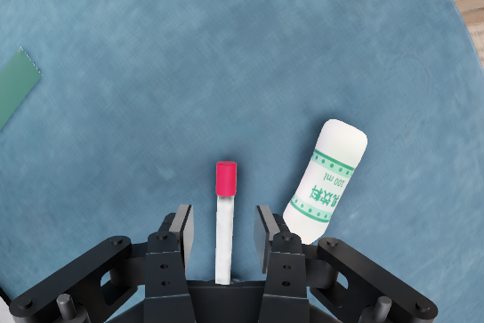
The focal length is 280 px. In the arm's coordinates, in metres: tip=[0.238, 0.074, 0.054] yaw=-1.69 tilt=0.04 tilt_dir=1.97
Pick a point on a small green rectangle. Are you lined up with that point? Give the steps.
Small green rectangle: pixel (12, 92)
Spot straight below the gripper: (226, 185)
Error right in the picture ≈ -0.211 m
Error up in the picture ≈ 0.088 m
Picture right, in the arm's axes = (cos(yaw), sin(yaw)) = (cos(-1.69), sin(-1.69)) = (-0.119, -0.993)
Picture up, in the arm's axes = (-sin(yaw), cos(yaw)) = (0.993, -0.119)
Move = error right × picture right + error up × picture up = -0.211 × (-0.119, -0.993) + 0.088 × (0.993, -0.119) = (0.112, 0.199) m
New position = tip + move = (0.238, 0.074) + (0.112, 0.199) = (0.350, 0.273) m
Distance to move = √(0.112² + 0.199²) = 0.228 m
Lined up (within 0.02 m)? 0.228 ≥ 0.02, so no
